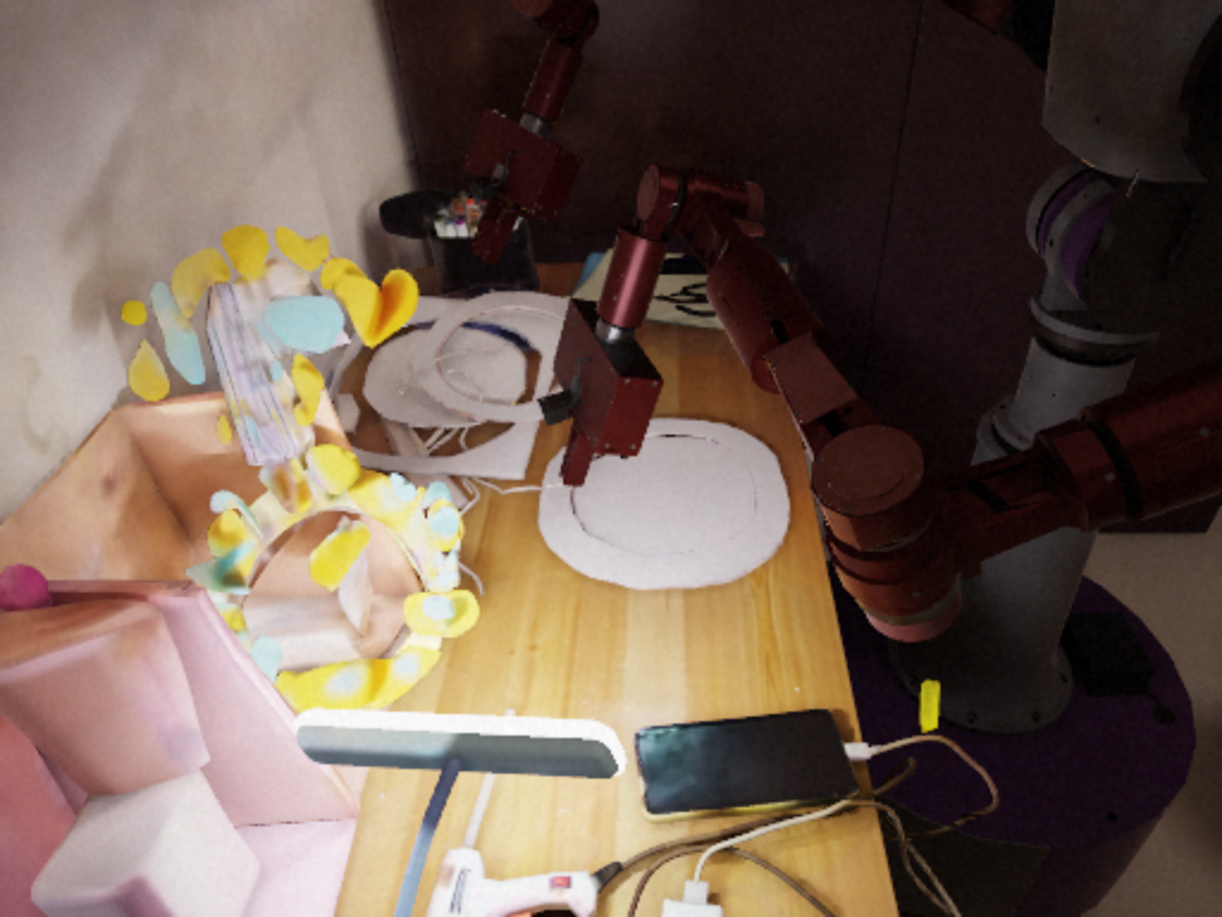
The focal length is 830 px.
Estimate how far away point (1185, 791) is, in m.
1.378
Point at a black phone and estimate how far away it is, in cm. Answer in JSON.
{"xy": [698, 767], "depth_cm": 63.6}
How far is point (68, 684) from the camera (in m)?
0.451
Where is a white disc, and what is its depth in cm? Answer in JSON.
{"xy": [628, 564], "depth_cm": 81.4}
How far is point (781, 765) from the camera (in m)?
0.633
